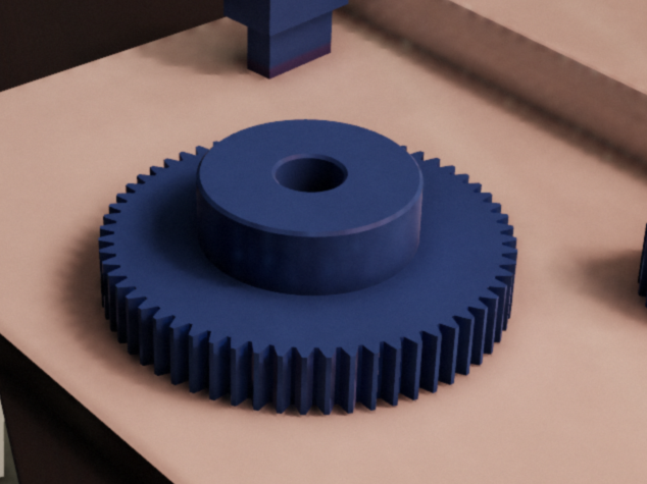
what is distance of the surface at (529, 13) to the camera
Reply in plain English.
The distance from the camera to the surface at (529, 13) is 31.3 cm.
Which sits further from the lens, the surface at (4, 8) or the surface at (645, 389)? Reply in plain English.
Checking the surface at (645, 389) against the surface at (4, 8), the farther from the camera turns out to be the surface at (4, 8).
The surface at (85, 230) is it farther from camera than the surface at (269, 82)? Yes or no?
no
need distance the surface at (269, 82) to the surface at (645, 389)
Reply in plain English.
Going straight from the surface at (269, 82) to the surface at (645, 389) covers 10.6 cm.
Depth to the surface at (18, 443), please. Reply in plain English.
The depth of the surface at (18, 443) is 23.7 cm.
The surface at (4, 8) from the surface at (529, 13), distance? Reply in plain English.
The estimated distance from the surface at (529, 13) to the surface at (4, 8) is 11.2 cm.
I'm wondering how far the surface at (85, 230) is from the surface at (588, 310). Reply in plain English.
The estimated distance from the surface at (85, 230) to the surface at (588, 310) is 8.0 cm.
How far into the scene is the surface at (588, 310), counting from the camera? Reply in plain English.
In this image, the depth of the surface at (588, 310) is roughly 25.8 cm.
